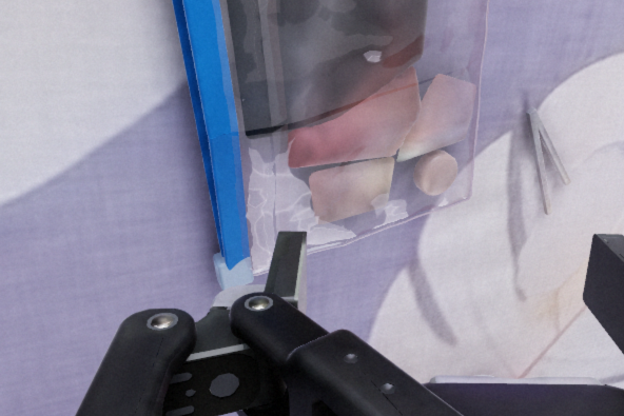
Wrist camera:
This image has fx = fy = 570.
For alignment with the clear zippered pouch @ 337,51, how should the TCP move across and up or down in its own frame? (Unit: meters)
left: 0.032 and up: 0.056
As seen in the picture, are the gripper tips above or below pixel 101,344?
above
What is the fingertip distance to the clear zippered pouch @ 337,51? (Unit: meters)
0.068
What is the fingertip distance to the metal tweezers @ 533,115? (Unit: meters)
0.121
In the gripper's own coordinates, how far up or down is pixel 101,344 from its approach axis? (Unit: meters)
down: 0.055
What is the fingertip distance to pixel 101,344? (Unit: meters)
0.136
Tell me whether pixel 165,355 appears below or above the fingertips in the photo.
below
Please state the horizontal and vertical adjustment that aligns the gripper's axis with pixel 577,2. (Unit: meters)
right: 0.076 and up: 0.068
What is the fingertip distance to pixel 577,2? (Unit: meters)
0.148
